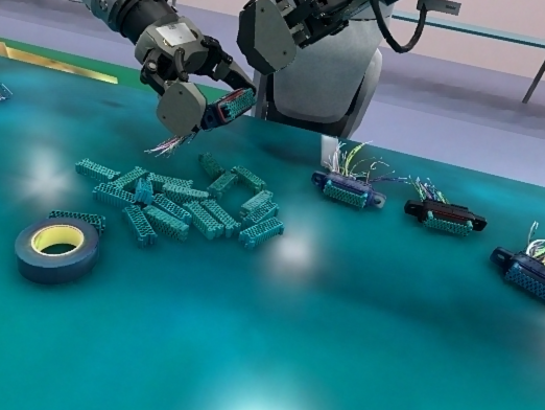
Does the teal insert at (143, 238) fall at a range of less than 59 centimetres from the camera? True or false? True
Could you figure out which of the electrical connector at (218, 114) and the black wired connector at (426, 206) is farther away? The black wired connector
Compared with the point at (9, 291), is the point at (266, 37) closer to the camera? True or false? False
Relative to the camera, is the point at (304, 141) nearer than the point at (320, 384)? True or false? False
Please determine how far apart the teal insert at (143, 238) and the black wired connector at (426, 206) are. 33 centimetres
How far does the point at (383, 225) lie from the point of view of this shot? 48 centimetres
depth of the point at (489, 260) 47 centimetres
